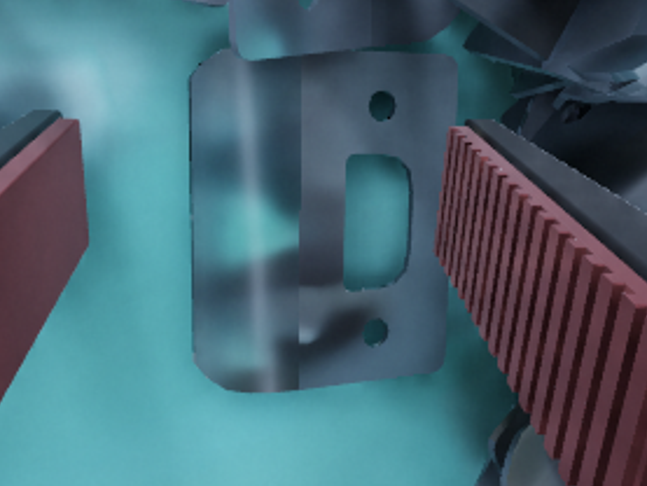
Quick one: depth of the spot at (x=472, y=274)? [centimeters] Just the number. 10.4
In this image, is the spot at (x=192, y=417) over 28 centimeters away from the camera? no
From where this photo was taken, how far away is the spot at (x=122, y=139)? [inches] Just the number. 4.9
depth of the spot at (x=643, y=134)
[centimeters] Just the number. 11.7
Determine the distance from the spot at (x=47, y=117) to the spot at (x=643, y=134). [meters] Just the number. 0.089
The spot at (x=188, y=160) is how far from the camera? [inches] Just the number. 5.1
